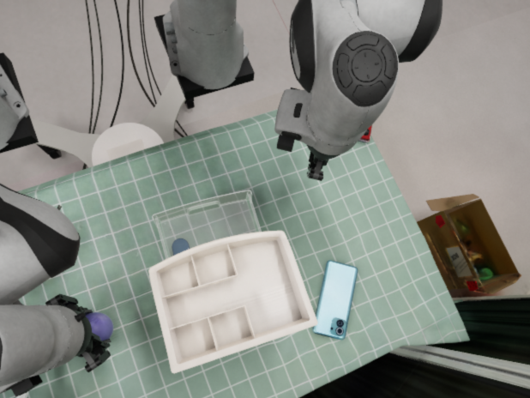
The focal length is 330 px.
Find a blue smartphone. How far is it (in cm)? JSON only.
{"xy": [340, 278], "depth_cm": 73.9}
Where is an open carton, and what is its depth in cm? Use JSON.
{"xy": [460, 257], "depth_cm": 133.8}
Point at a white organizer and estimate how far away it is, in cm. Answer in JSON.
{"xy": [249, 275], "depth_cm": 53.3}
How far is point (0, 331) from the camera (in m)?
0.323
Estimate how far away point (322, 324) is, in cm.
71.6
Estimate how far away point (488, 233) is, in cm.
138.1
